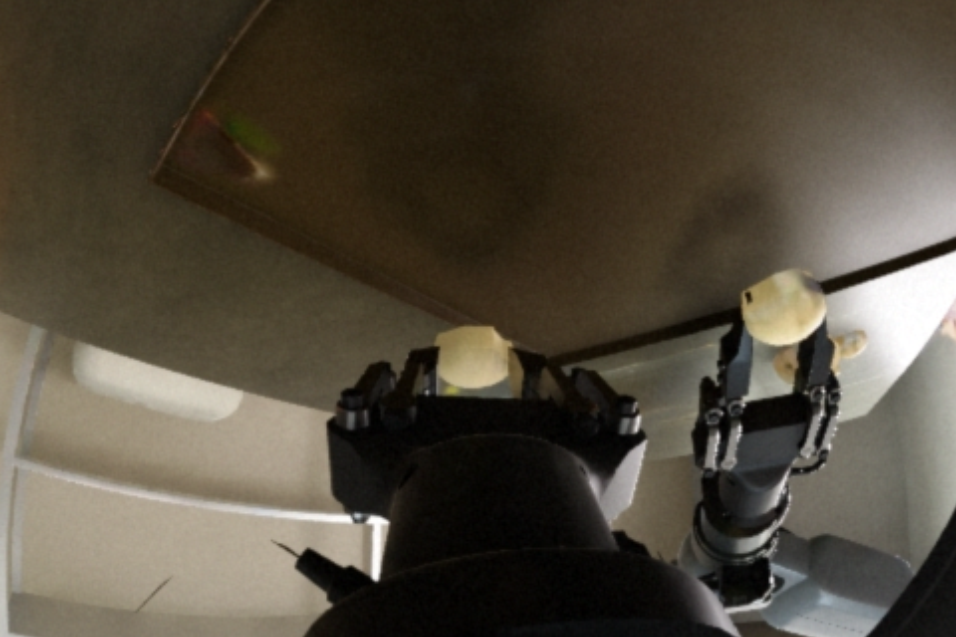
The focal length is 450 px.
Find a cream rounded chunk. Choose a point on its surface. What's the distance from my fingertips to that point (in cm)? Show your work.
Where the fingertips would meet: pixel (473, 351), depth ≈ 23.8 cm
Cream rounded chunk: pixel (469, 367), depth ≈ 21.1 cm
Ahead = object depth - fingertip depth = 21.1 - 23.8 = -2.7 cm
Right of the fingertips ≈ -0.3 cm
Down from the fingertips ≈ 0.5 cm
Straight-line distance = √(ahead² + right² + down²) = √((-2.7)² + (-0.3)² + 0.5²) = 2.8 cm
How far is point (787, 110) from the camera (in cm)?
15.1
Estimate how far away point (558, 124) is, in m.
0.178
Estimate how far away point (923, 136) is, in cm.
13.7
